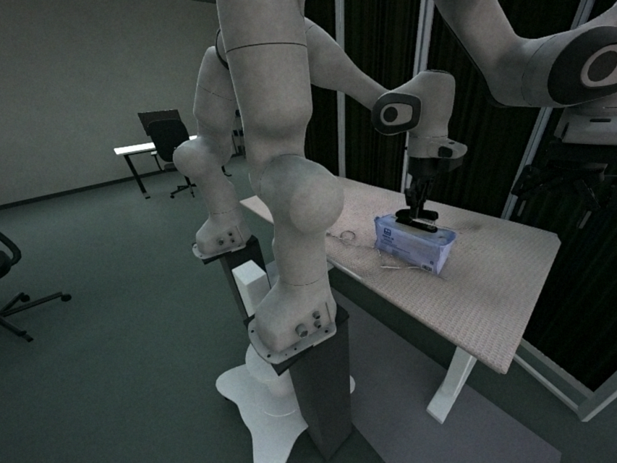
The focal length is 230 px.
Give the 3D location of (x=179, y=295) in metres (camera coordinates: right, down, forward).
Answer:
(-0.981, 0.490, 1.809)

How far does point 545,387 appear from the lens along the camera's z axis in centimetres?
97.4

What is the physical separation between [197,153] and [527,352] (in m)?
1.732

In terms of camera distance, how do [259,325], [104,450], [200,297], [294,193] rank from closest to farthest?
1. [294,193]
2. [259,325]
3. [104,450]
4. [200,297]

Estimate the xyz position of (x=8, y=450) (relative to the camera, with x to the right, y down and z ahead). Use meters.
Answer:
(-1.310, 0.960, 1.084)

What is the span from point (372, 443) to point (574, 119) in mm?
1192

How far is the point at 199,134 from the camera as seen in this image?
76.2 centimetres

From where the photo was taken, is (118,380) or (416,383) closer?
(416,383)

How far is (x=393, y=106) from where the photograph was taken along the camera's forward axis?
0.501 m

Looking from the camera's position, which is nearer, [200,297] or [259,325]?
[259,325]

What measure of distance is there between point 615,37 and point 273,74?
424 mm

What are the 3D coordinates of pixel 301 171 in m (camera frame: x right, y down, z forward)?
(-0.008, -0.084, 0.319)

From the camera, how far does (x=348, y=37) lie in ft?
3.767

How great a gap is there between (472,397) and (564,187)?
1050mm

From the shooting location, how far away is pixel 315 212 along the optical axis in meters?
0.312

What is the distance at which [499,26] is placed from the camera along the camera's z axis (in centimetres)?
34.5

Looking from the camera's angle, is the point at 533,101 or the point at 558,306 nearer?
the point at 533,101

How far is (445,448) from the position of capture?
2.818ft

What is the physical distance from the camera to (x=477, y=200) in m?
1.002

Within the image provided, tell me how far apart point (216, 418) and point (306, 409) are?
554 millimetres

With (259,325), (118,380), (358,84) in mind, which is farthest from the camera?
(118,380)

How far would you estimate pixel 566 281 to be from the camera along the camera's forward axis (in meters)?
0.815

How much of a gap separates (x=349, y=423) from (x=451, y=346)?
0.698 metres
